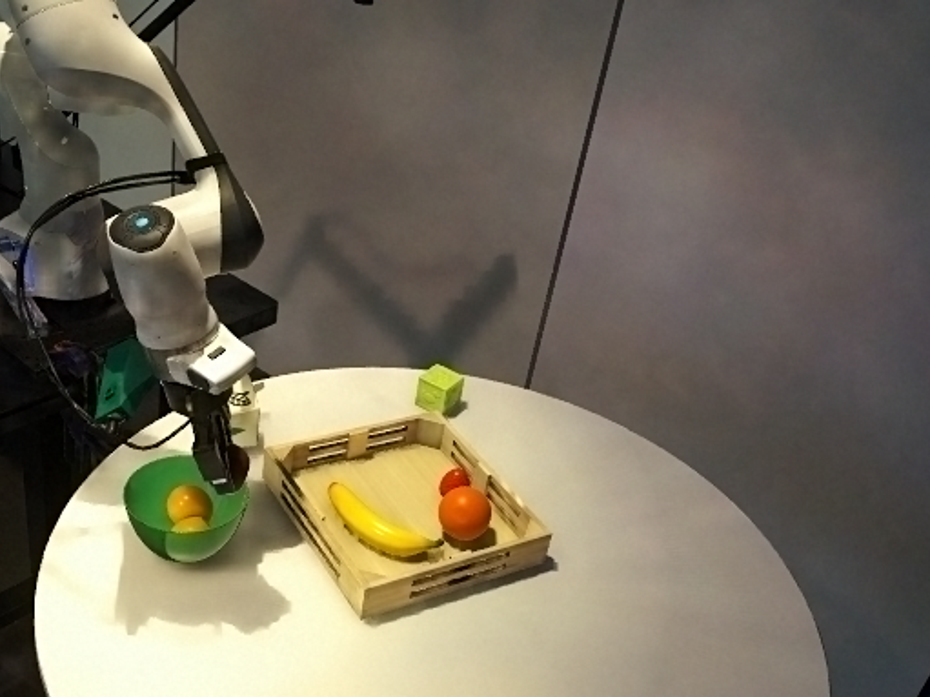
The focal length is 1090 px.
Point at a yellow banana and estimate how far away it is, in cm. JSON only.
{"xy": [363, 526], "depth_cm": 142.2}
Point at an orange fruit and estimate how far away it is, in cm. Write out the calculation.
Pixel: (461, 512)
Endpoints: (465, 486), (465, 540)
Size in pixels = 540 - 486 = 54 px
Physical size ≈ 7.2 cm
Distance = focal length * physical size / size in pixels = 1090 * 7.2 / 54 = 145.3 cm
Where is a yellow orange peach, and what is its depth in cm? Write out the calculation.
Pixel: (195, 501)
Endpoints: (167, 504), (212, 502)
Size in pixels = sqrt((212 - 167)^2 + (504 - 502)^2) = 45 px
Physical size ≈ 5.7 cm
Distance = focal length * physical size / size in pixels = 1090 * 5.7 / 45 = 138.1 cm
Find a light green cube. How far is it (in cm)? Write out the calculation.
Pixel: (444, 399)
Endpoints: (418, 383), (460, 396)
Size in pixels = sqrt((460 - 418)^2 + (396 - 383)^2) = 44 px
Physical size ≈ 7.0 cm
Distance = focal length * physical size / size in pixels = 1090 * 7.0 / 44 = 173.4 cm
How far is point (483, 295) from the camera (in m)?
2.46
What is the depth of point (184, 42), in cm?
279.9
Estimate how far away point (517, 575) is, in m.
1.44
